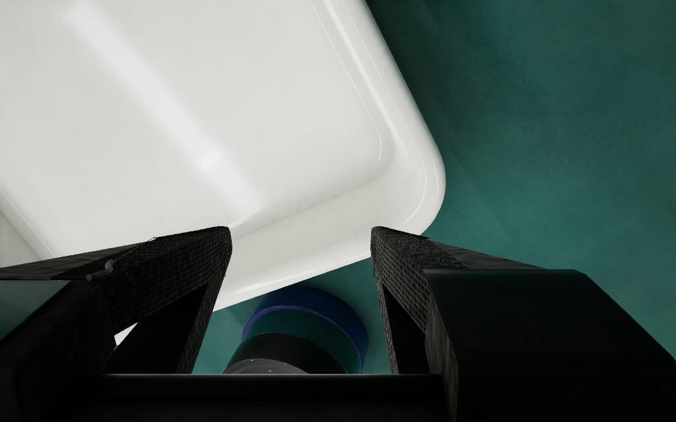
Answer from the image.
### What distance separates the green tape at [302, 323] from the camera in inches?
roughly 10.3in

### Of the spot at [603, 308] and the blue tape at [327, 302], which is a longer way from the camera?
the blue tape at [327, 302]

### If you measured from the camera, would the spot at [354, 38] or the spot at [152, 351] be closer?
the spot at [152, 351]

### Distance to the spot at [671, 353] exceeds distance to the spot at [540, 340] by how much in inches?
roughly 7.3in

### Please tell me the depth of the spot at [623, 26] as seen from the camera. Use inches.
roughly 7.4in

